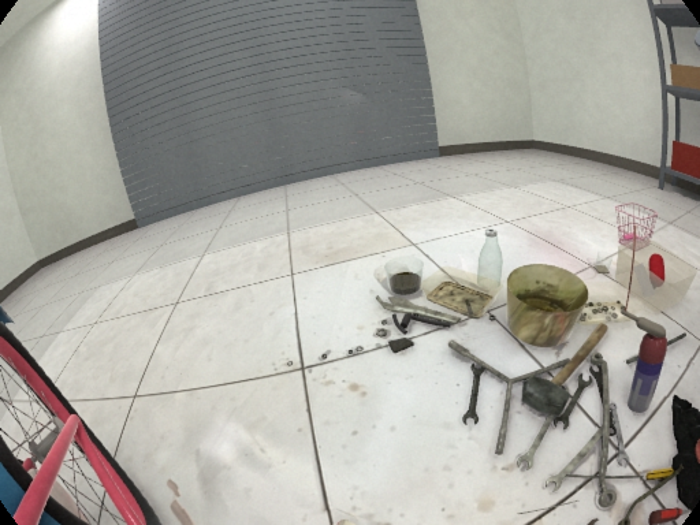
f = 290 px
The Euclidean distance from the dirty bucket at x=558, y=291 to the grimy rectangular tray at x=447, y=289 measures 25.6 centimetres.
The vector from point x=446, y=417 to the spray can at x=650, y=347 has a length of 32.0 centimetres.
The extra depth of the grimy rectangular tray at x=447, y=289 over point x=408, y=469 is 34.5 centimetres.
